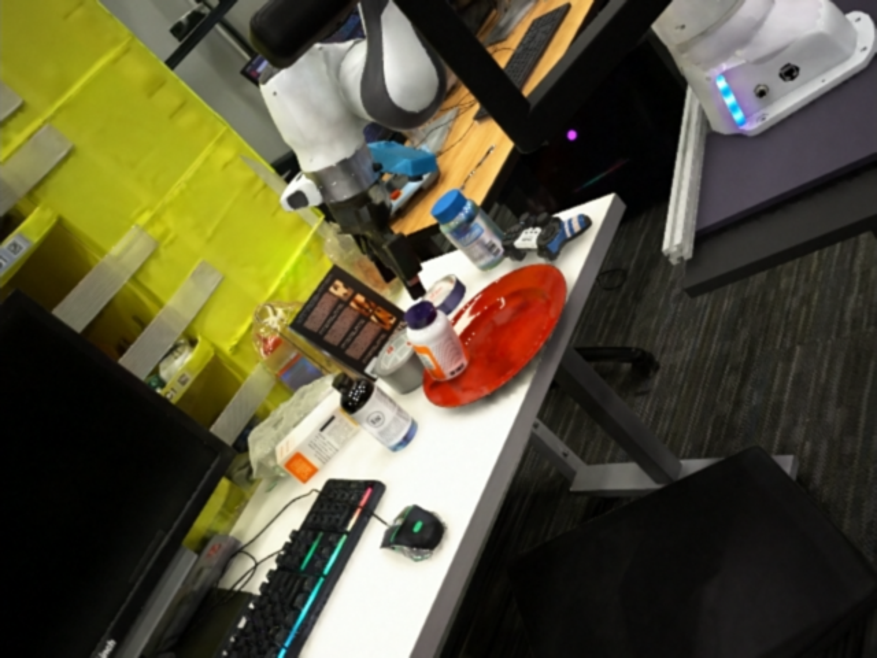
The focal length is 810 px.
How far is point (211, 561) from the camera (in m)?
1.269
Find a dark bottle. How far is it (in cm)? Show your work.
Pixel: (381, 428)
Edge pixels: (350, 390), (410, 442)
Size in the image = √((410 - 350)² + (442 - 390)²) = 79 px
Actual size ≈ 11.6 cm
Distance from the camera = focal length · actual size / size in the image = 810 · 11.6 / 79 = 118.9 cm
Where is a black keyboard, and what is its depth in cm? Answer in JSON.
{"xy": [273, 631], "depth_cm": 100.9}
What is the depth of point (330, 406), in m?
1.272
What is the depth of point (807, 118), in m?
0.953
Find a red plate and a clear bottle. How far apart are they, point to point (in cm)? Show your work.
Red plate: pixel (526, 321), depth ≈ 113.8 cm
Clear bottle: pixel (462, 230), depth ≈ 129.1 cm
Difference across the image ≈ 16.9 cm
Depth difference = 129.1 - 113.8 = 15.3 cm
Total distance = √(difference across the image² + depth difference²) = √(16.9² + 15.3²) = 22.8 cm
